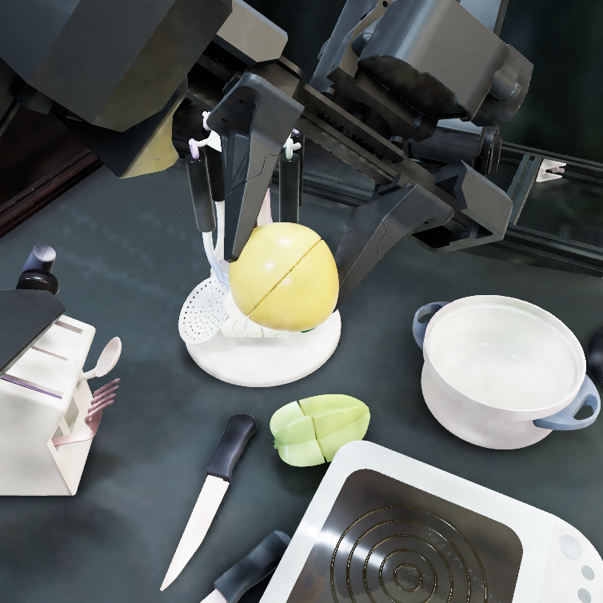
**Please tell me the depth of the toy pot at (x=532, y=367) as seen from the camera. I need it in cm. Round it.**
50

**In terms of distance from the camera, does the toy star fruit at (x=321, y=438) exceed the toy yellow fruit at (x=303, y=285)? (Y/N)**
Y.

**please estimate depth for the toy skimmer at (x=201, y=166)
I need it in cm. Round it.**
41

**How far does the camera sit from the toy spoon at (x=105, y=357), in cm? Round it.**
43

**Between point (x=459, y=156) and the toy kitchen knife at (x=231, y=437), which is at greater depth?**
point (x=459, y=156)

